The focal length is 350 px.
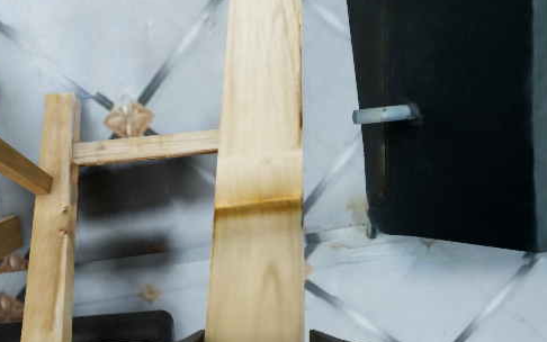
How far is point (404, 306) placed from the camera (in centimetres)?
68.7

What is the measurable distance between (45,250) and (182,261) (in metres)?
0.241

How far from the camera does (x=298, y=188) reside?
0.187 meters

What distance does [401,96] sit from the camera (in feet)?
1.810

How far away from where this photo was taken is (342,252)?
65.2 cm

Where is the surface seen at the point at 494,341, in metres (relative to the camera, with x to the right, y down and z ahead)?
(0.426, 0.336, 0.727)

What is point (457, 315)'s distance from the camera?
70.6 centimetres

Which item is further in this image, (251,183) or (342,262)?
(342,262)

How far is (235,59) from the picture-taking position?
207 millimetres

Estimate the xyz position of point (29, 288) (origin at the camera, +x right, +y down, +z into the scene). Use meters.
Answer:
(-0.307, 0.148, 0.398)

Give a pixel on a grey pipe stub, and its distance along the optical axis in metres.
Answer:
(373, 116), 0.516 metres

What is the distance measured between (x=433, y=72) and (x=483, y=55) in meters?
0.072

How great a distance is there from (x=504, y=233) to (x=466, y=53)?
21.2 cm

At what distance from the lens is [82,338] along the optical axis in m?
0.500

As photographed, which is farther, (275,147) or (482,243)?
(482,243)

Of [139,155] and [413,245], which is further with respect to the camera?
[413,245]

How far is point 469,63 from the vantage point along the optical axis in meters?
0.434

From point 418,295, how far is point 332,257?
0.609ft
